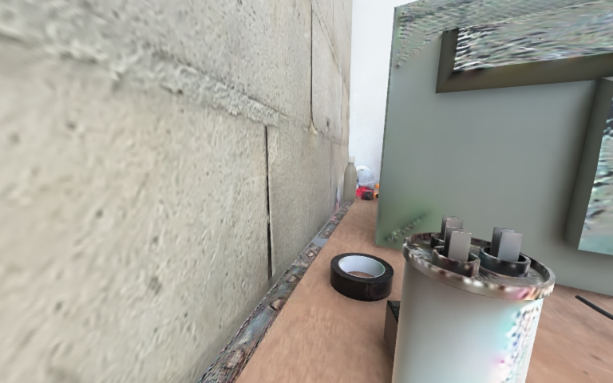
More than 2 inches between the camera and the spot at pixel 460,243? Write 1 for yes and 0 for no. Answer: 1
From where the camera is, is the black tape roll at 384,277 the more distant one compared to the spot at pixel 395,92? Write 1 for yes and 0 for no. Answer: 0
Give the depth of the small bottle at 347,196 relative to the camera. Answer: ~24.6 inches
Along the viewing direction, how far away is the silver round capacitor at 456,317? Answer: ~2.9 inches
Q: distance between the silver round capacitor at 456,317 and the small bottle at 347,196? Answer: ~21.8 inches
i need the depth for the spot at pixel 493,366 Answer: ~2.8 inches
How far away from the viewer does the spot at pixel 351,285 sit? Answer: ~8.0 inches
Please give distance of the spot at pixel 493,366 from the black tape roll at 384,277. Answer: ~5.4 inches
